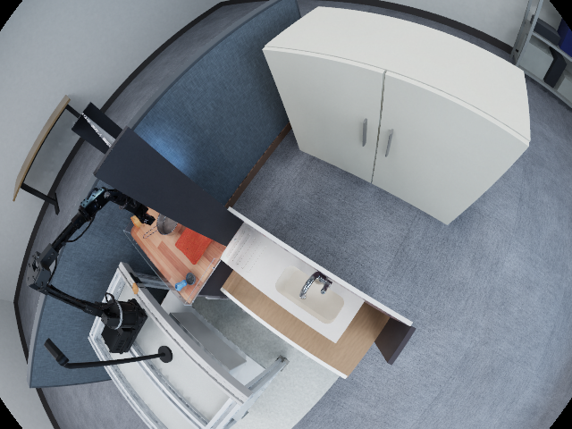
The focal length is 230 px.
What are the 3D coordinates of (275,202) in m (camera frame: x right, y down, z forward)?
(-0.056, -0.066, 1.277)

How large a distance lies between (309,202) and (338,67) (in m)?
0.735

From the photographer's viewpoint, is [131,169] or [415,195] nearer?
[131,169]

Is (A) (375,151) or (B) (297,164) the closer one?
(A) (375,151)

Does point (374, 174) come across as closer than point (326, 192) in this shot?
Yes

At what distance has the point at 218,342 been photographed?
0.852 meters

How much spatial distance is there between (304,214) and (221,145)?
54.2 centimetres

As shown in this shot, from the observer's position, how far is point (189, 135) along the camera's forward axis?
0.862 m

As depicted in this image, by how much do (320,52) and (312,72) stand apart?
8.8 centimetres

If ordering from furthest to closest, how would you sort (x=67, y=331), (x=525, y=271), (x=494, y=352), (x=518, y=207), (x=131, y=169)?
(x=518, y=207) → (x=525, y=271) → (x=494, y=352) → (x=67, y=331) → (x=131, y=169)

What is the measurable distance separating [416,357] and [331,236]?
742mm

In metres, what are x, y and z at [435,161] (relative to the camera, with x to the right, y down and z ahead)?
(0.516, -0.183, 0.679)

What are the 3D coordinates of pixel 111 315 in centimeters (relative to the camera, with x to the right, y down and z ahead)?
(-50.1, 29.1, 49.5)

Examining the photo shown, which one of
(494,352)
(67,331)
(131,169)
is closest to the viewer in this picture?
(131,169)

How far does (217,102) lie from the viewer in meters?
0.885

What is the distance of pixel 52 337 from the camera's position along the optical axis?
0.567m

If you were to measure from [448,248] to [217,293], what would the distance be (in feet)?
3.469

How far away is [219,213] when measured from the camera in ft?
1.749

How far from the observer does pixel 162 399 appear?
54.6cm

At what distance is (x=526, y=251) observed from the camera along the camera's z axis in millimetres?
795

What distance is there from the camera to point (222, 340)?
0.895 meters

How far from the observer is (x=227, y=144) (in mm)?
1067

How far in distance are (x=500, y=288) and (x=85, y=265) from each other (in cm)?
190.5
